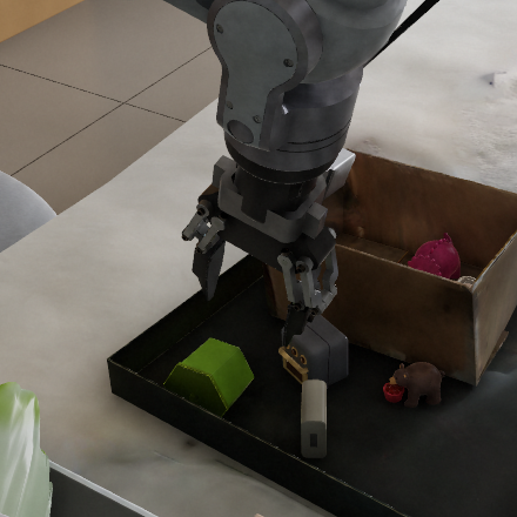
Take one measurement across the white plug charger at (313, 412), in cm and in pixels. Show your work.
True span ≈ 5.7 cm
Edge pixels: (313, 379), (313, 457)
Span in the image = 457 - 379 = 78 px
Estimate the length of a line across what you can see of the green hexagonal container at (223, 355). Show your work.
True span ≈ 4.6 cm
Edge pixels: (200, 346), (245, 388)
Span in the image = sqrt((245 - 200)^2 + (388 - 346)^2) = 62 px
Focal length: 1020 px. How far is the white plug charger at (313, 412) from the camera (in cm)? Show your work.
Depth = focal length * true span / span in the image = 1020 * 5.7 / 78 = 74.5 cm
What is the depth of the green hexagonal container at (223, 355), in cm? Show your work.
Depth = focal length * true span / span in the image = 1020 * 4.6 / 62 = 75.7 cm
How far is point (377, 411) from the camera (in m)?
0.783
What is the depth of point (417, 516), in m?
0.693
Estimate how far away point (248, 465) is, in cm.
74.1
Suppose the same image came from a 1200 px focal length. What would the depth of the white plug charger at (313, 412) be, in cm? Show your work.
Depth = focal length * true span / span in the image = 1200 * 5.7 / 78 = 87.7 cm
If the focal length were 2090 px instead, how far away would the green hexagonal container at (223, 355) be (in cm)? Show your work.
Depth = focal length * true span / span in the image = 2090 * 4.6 / 62 = 155.1 cm
